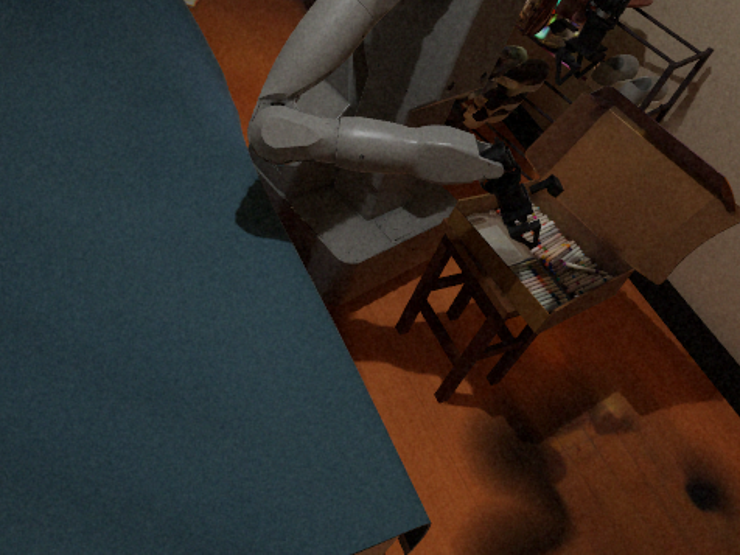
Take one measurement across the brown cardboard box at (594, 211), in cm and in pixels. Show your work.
Physical size ≈ 45.8 cm
Endpoints: (537, 138), (650, 281)
Apparent size = √((650 − 537)² + (281 − 138)²) = 182 px
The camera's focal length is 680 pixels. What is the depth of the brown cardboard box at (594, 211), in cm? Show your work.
Depth = focal length × physical size / apparent size = 680 × 45.8 / 182 = 171.1 cm
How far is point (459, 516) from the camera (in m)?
1.691
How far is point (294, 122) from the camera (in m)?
1.277
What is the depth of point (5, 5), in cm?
174.8
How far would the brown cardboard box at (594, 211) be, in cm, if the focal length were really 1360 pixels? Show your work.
Depth = focal length × physical size / apparent size = 1360 × 45.8 / 182 = 342.2 cm
